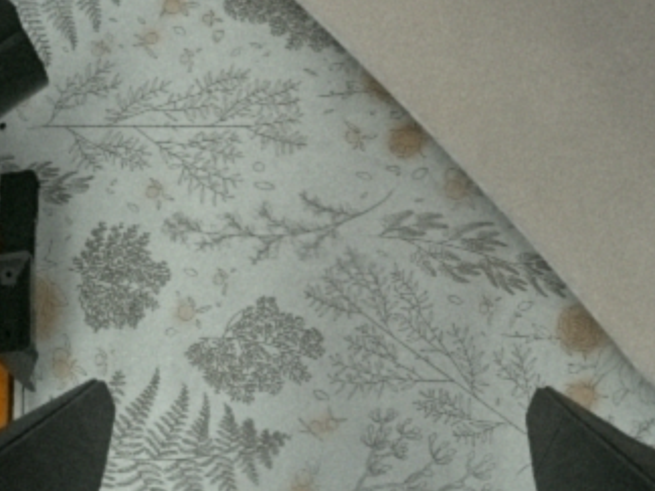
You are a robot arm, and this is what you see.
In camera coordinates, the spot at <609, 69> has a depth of 8.1 inches.
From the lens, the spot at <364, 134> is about 16.8 inches away.
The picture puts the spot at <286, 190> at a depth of 16.6 inches.
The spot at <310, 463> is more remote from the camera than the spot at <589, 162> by 5.3 inches.
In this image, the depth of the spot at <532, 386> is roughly 15.8 inches.
